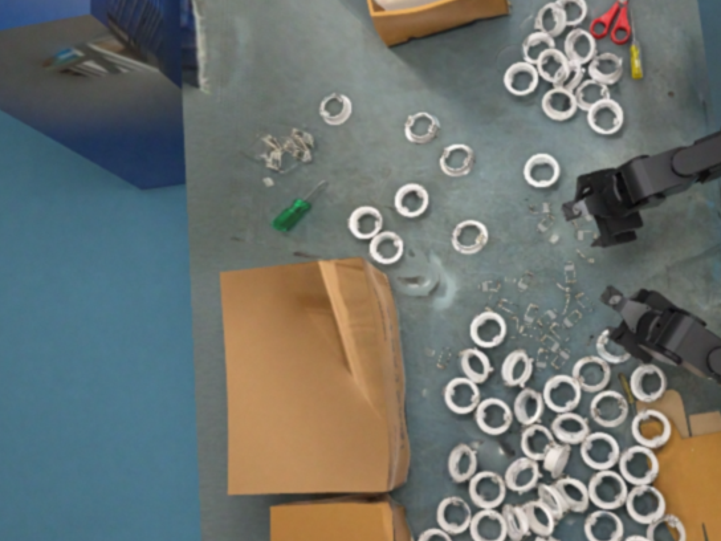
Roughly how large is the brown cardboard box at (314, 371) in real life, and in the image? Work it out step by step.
Physical span ≈ 37.5 cm
Edges: (310, 261), (319, 491)
Span in the image = √((319 - 310)² + (491 - 261)²) = 230 px
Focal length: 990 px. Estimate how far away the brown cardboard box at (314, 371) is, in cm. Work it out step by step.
Distance from the camera = focal length · physical span / span in the image = 990 · 37.5 / 230 = 161.4 cm
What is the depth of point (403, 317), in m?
1.790
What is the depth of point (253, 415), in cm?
161.3
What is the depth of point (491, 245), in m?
1.777
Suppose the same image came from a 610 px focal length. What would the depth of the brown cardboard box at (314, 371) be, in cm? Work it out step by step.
Distance from the camera = focal length · physical span / span in the image = 610 · 37.5 / 230 = 99.5 cm
